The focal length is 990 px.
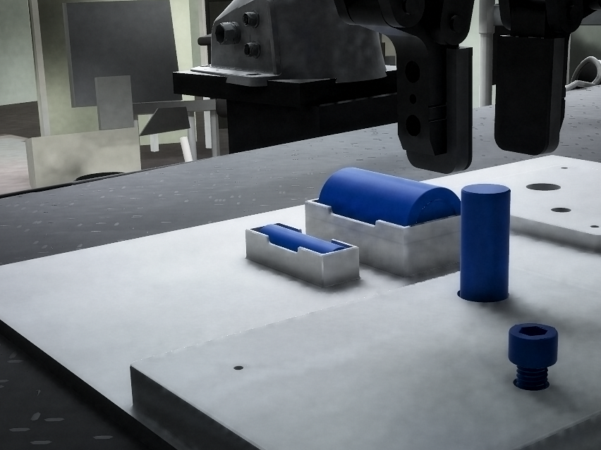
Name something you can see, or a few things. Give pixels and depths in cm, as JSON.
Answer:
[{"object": "small blue screw", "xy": [539, 342], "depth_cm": 24.8}, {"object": "blue peg", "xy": [484, 216], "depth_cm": 31.4}]

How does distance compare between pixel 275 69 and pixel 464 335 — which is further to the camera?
pixel 275 69

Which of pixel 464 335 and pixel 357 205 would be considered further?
pixel 357 205

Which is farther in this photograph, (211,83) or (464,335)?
(211,83)

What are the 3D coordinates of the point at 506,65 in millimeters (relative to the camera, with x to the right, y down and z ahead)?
(67, -52, 325)

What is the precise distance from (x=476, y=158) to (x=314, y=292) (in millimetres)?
313

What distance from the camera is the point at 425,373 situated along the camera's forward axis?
0.871 feet

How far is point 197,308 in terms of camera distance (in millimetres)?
365

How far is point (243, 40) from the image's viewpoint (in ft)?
3.35

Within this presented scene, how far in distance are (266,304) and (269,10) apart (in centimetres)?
64.2

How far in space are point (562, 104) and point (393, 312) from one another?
88mm

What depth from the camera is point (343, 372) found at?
268mm

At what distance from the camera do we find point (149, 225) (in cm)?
51.5

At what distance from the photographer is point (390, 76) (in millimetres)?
1021

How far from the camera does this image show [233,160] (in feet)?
2.23

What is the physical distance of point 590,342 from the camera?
0.28 metres

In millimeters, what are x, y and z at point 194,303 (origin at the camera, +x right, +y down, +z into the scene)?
(-40, 29, 369)

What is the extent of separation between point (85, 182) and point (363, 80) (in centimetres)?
42.2
